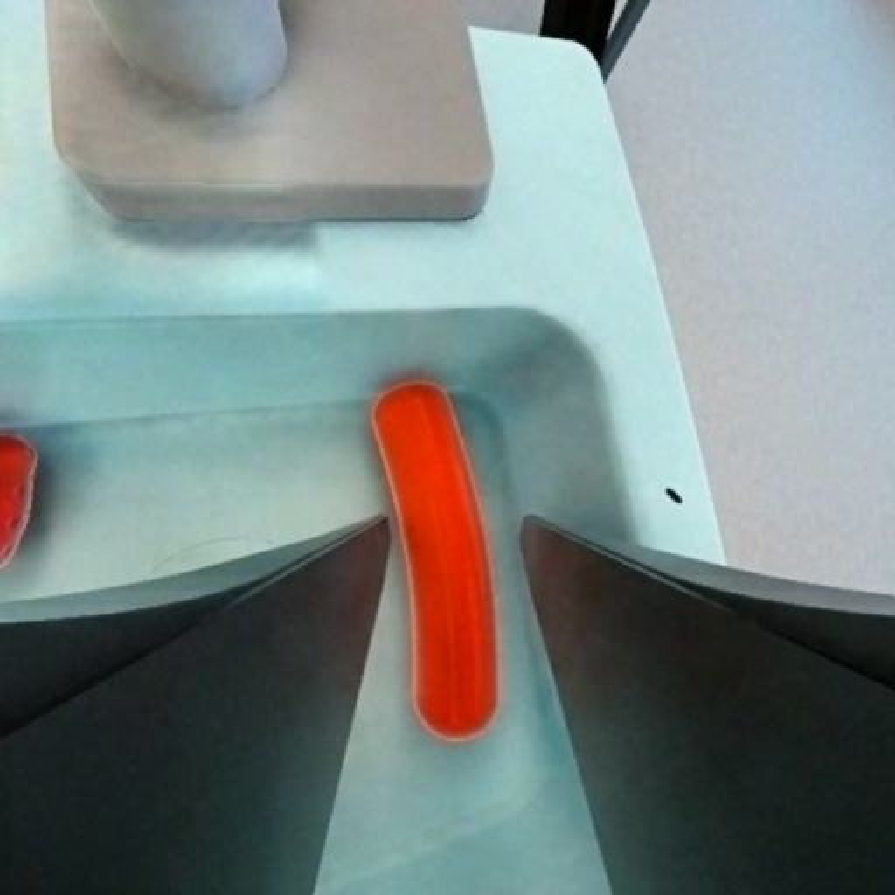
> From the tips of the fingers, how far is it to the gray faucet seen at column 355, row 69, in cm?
10.7 cm.
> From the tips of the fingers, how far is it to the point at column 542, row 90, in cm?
11.7 cm.
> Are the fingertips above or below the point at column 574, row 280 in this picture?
Below.
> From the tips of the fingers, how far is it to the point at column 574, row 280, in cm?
7.3 cm.
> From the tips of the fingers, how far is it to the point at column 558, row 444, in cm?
3.9 cm.
